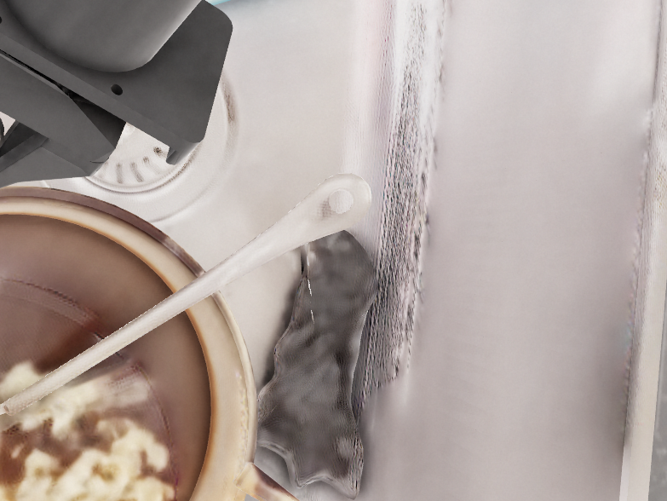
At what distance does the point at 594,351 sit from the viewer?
0.469 meters

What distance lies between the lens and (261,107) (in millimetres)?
621

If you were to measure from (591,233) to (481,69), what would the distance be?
143mm

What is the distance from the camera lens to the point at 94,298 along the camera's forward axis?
0.554 m

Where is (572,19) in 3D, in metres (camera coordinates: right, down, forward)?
(0.111, -0.108, 0.513)

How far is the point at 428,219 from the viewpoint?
619mm

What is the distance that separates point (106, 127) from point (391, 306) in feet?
1.036

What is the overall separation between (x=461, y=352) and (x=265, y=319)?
116mm

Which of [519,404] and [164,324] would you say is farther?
[164,324]

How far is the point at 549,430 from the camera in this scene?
49.3 centimetres

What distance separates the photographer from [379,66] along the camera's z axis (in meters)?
0.642

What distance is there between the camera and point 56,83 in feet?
1.079

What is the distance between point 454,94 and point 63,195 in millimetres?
230

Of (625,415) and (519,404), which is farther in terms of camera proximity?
(519,404)

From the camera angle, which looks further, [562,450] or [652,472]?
[562,450]

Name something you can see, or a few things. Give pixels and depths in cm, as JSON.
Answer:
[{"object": "serving spoon", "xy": [275, 244], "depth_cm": 51.9}, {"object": "dark grey cloth", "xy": [315, 341], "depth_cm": 61.7}]

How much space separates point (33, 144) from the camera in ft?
1.150

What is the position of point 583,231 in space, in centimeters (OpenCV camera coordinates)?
(11.0, -0.9, 48.6)
